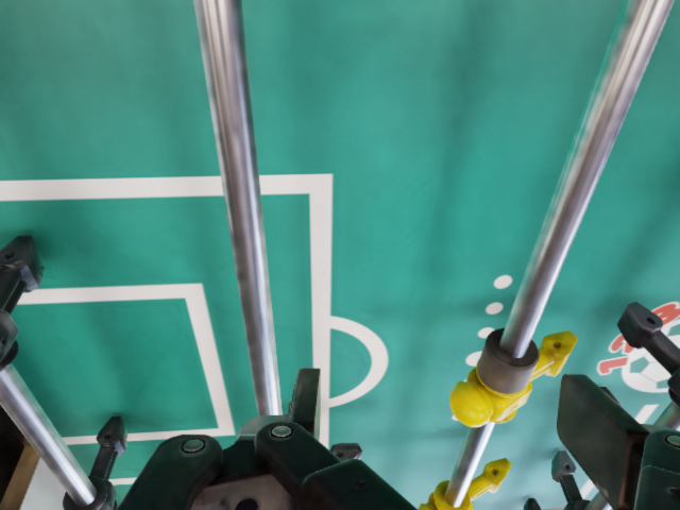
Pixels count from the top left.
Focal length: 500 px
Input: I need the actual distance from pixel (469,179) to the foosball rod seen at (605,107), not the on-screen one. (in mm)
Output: distance from pixel (469,179) to the foosball rod seen at (605,107) is roughly 118 millimetres
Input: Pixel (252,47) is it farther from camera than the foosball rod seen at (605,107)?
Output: yes
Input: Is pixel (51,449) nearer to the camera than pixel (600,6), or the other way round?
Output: Between pixel (600,6) and pixel (51,449), the one closer to the camera is pixel (600,6).
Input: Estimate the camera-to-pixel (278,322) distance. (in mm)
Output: Along the camera's viewing axis, pixel (278,322) is 384 millimetres out.
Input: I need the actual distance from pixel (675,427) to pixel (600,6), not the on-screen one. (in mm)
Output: The distance of pixel (675,427) from pixel (600,6) is about 304 millimetres.
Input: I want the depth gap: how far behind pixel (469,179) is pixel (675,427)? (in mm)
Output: The range offset of pixel (675,427) beyond pixel (469,179) is 60 millimetres.
